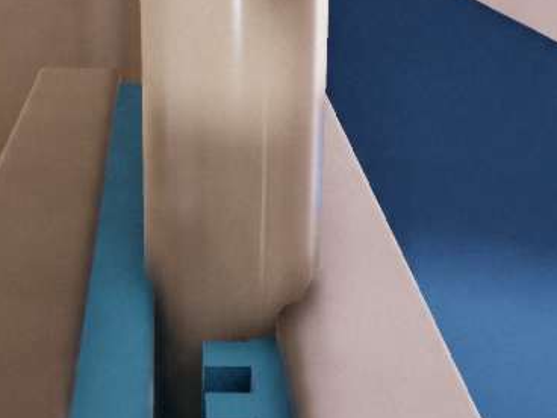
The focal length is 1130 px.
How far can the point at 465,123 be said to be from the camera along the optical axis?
0.15 metres

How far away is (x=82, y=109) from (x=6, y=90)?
0.244 feet

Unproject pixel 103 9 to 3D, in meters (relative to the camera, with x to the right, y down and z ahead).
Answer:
(-0.021, -0.024, 0.136)

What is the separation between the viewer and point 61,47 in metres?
0.14

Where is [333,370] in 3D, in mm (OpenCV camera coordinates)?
(2, 6, 46)

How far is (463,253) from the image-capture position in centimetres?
16.0

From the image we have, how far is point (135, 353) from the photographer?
0.05 metres

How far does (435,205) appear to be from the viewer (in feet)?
0.52

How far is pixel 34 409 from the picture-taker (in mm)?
42

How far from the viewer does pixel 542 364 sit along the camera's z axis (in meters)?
0.16

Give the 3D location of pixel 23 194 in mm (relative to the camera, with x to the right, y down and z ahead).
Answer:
(-14, -1, 60)

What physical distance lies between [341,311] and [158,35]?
1.4 cm

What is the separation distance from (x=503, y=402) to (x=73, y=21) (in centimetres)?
8.0

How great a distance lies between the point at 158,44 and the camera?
0.158 feet

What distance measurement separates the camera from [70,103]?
0.07m

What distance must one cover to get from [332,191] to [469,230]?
0.10 m
